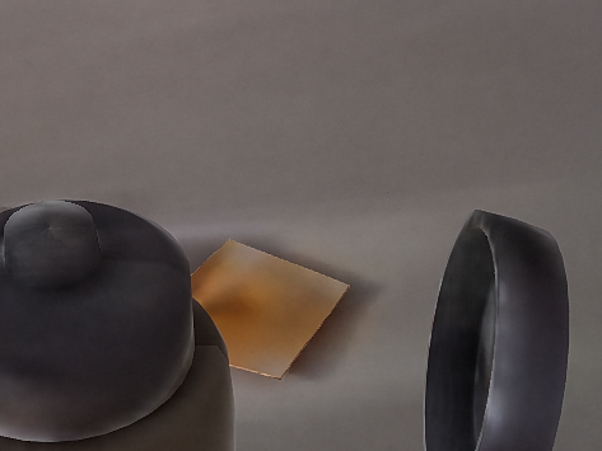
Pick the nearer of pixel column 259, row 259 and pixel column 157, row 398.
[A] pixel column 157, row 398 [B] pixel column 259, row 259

A

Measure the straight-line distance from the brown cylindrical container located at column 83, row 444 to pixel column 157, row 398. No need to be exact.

0.02 meters

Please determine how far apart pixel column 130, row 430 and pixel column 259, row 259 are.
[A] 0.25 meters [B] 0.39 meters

A

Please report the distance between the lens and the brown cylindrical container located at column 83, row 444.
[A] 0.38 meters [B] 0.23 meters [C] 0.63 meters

A

